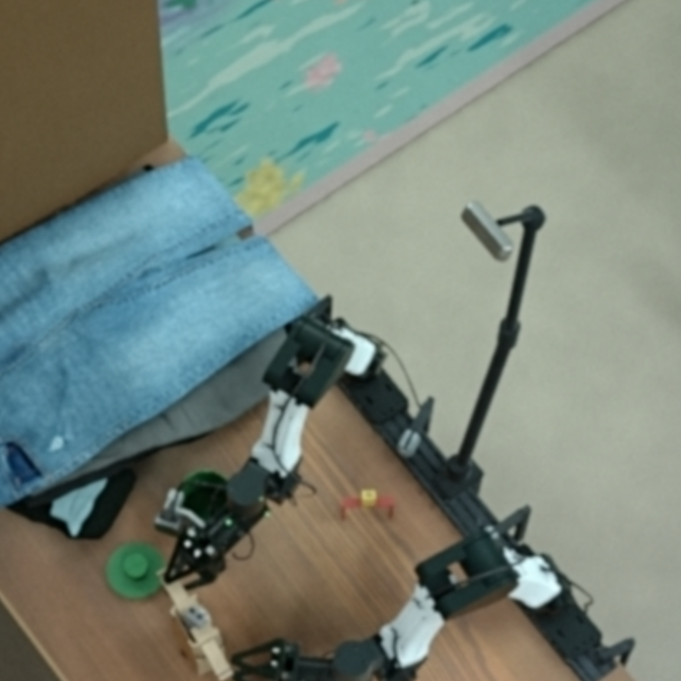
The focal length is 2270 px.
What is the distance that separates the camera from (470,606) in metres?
3.25

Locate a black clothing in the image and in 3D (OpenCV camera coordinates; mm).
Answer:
(123, 484), at (-355, 235, 3702)

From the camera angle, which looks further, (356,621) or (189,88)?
(189,88)

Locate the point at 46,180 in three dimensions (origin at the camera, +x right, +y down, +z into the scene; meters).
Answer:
(-0.497, -0.270, 3.831)

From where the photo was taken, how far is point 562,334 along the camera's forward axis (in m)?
4.68

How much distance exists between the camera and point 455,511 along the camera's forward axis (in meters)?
3.70

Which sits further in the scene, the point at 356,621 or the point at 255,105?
the point at 255,105

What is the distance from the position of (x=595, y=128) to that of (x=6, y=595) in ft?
6.18

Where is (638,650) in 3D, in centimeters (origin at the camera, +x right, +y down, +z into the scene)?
(57.5, 59.7, 438.9)

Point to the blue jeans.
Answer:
(19, 405)

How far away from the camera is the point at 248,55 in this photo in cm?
495.5

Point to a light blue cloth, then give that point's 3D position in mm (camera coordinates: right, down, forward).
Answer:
(74, 514), at (-429, 281, 3657)

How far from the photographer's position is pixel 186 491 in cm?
368.2

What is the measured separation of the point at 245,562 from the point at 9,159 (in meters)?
0.76

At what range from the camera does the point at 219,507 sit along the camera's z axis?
145.35 inches

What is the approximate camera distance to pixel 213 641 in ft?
11.28

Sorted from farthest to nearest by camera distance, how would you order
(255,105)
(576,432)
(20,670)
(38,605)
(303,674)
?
(255,105)
(576,432)
(38,605)
(303,674)
(20,670)

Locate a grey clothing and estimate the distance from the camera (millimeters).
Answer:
(235, 393), 3766 millimeters

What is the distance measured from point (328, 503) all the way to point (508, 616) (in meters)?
0.35

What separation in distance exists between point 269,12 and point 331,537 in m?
1.69

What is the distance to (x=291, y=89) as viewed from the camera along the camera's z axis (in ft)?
16.14

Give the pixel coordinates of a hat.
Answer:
(140, 570)
